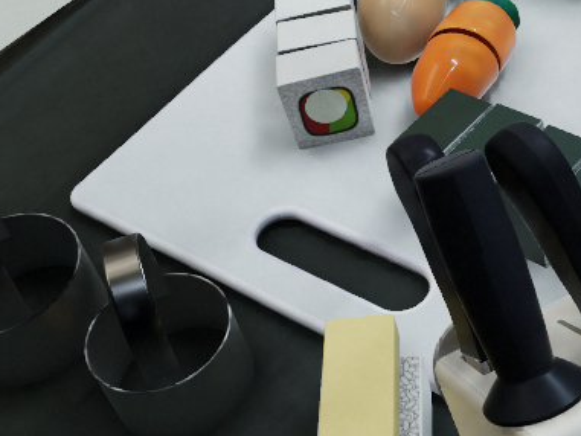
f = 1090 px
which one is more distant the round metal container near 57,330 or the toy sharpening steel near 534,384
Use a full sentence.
Between the round metal container near 57,330 and the toy sharpening steel near 534,384, the object deeper in the scene is the round metal container.
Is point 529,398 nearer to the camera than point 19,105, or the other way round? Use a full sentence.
Between point 19,105 and point 529,398, the lens is nearest to point 529,398.
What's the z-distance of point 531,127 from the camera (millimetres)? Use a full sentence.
The distance between the camera and point 531,127 comes out to 224 mm.
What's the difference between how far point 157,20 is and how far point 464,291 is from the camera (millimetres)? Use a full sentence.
Along the optical axis, point 157,20 lies beyond point 464,291 by 383 mm.
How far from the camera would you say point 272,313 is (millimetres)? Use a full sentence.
The depth at point 272,313 is 436 mm.
